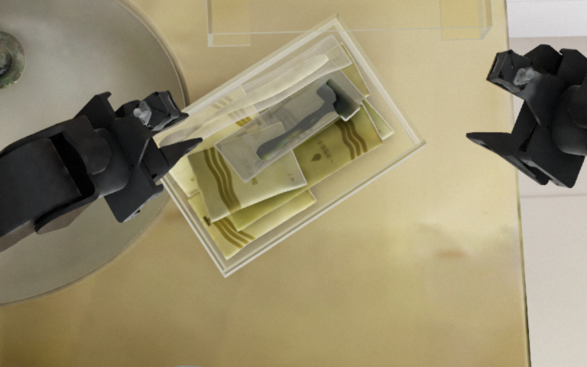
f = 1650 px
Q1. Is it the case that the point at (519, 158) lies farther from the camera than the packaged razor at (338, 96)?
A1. no

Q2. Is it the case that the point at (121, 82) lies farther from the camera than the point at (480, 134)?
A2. yes

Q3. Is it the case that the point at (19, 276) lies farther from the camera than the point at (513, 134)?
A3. yes

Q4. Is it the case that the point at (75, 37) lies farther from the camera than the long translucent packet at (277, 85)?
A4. yes

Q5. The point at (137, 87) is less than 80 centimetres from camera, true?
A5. no

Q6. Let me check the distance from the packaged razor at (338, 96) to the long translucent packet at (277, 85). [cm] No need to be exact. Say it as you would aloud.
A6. eight centimetres

